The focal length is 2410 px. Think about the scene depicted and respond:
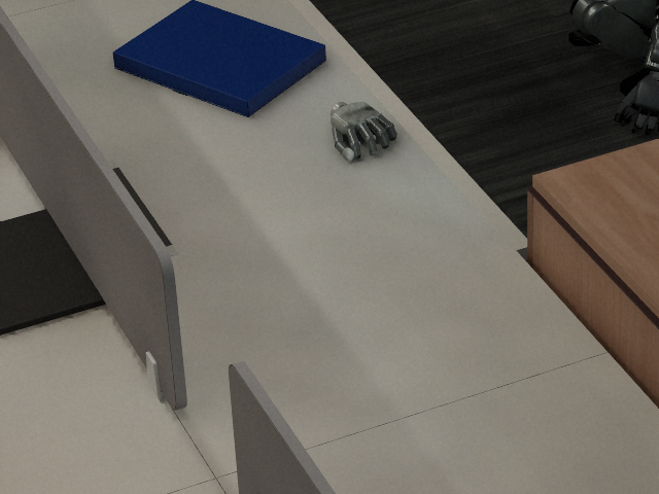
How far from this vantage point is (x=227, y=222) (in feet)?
13.22

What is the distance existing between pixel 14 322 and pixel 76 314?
102 millimetres

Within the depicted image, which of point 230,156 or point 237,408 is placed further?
point 230,156

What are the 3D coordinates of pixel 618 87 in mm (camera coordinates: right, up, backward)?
(687, 379, -5737)

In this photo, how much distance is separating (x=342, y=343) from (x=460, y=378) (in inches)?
8.05

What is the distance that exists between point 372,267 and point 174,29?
0.81 m

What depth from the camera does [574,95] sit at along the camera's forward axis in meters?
5.72

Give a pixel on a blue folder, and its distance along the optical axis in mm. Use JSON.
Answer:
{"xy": [174, 55], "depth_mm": 4418}

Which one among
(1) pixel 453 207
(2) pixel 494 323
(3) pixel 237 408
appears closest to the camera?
(3) pixel 237 408

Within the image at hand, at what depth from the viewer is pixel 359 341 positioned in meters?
3.75

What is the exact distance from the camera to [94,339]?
3.79m

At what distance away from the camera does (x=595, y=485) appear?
3.45 meters

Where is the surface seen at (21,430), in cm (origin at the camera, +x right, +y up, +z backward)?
(-46.2, -27.5, -360.9)

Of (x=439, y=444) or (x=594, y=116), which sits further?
(x=594, y=116)

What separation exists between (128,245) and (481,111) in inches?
87.28

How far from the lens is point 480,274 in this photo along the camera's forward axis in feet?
12.73

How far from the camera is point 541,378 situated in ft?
11.99

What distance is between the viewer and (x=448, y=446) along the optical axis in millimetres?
3534
